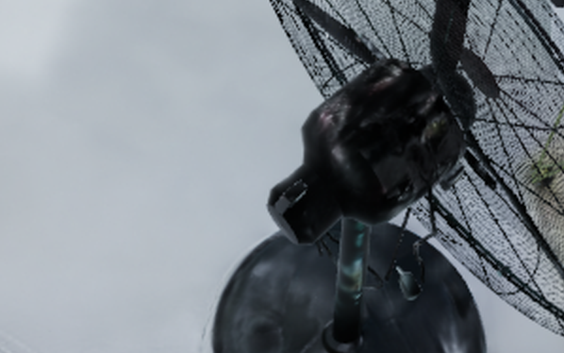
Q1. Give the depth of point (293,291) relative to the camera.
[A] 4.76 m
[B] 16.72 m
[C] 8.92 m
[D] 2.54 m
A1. A

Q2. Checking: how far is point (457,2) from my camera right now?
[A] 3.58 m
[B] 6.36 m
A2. A

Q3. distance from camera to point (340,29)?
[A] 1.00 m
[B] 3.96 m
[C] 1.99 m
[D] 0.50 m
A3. B

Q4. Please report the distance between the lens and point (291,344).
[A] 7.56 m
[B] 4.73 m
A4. B

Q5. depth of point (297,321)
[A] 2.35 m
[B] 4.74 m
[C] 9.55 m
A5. B

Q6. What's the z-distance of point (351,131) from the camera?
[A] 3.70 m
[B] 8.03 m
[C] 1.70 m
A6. A

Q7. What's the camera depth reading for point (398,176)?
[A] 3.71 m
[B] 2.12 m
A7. A

